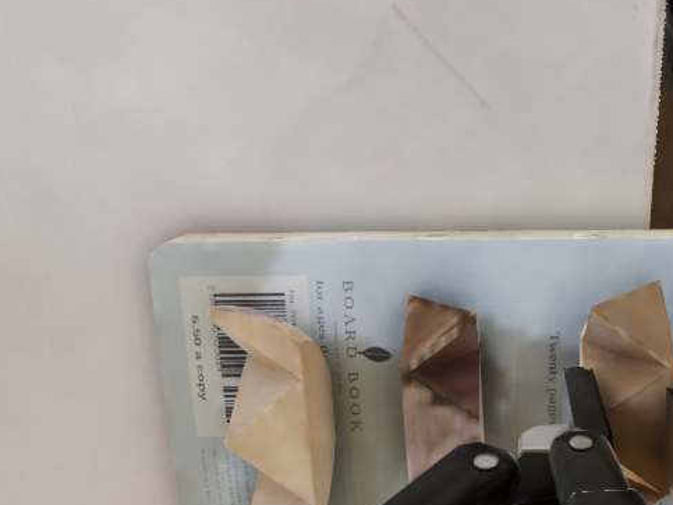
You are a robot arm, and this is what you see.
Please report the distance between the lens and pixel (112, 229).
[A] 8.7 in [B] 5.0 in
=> [A] 8.7 in
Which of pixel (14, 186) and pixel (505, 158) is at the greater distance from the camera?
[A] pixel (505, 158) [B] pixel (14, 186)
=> [B] pixel (14, 186)
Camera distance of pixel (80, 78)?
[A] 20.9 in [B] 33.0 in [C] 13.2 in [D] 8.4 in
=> [D] 8.4 in
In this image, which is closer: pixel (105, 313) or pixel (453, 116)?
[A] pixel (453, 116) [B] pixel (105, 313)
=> [A] pixel (453, 116)
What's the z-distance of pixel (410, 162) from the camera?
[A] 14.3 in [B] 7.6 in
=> [B] 7.6 in
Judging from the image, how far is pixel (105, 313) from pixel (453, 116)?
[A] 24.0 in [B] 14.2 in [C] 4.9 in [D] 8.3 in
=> [C] 4.9 in
